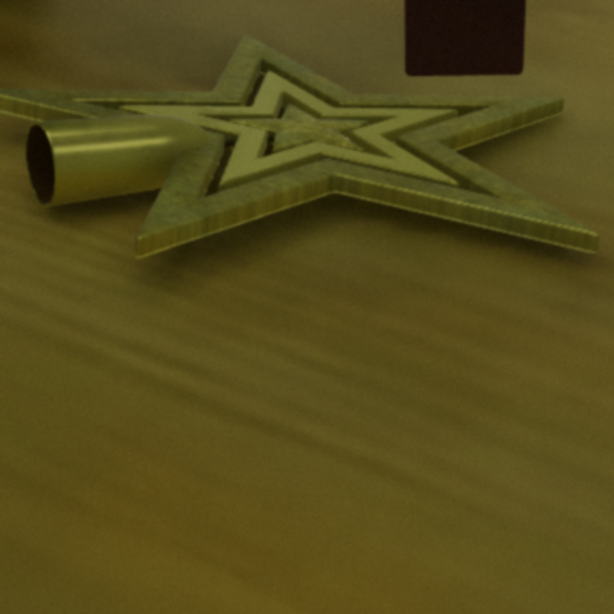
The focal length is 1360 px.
the point at x=466, y=5 distance from viewpoint: 9 in.
the point at x=422, y=15 range from camera: 9 in.
deeper of the point at x=111, y=160 and the point at x=520, y=31: The point at x=111, y=160.
the point at x=111, y=160–the gold star tree topper near x=322, y=124 distance: 2 in.
the gold star tree topper near x=322, y=124 depth value: 13 in.
